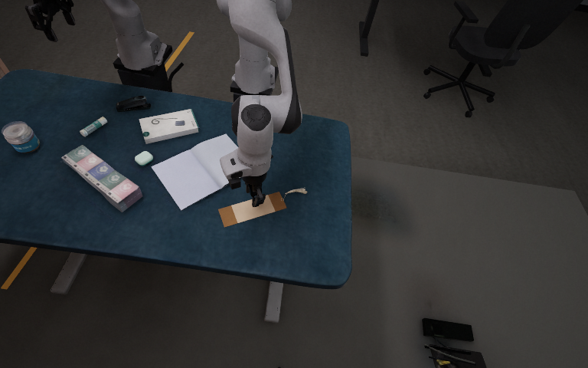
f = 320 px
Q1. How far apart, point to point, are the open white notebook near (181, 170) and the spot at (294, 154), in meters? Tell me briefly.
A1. They're about 0.399 m apart.

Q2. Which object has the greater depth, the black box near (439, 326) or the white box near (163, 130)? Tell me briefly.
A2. I think the black box.

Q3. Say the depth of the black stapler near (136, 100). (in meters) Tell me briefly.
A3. It's 1.187 m away.

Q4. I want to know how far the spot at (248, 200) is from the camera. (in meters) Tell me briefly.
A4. It's about 1.037 m away.

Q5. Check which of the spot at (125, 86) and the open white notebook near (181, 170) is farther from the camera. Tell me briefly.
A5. The spot at (125, 86) lies farther out.

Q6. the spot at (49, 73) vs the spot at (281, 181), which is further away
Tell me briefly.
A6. The more distant is the spot at (49, 73).

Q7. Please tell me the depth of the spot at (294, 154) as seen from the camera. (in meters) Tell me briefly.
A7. About 1.181 m from the camera.

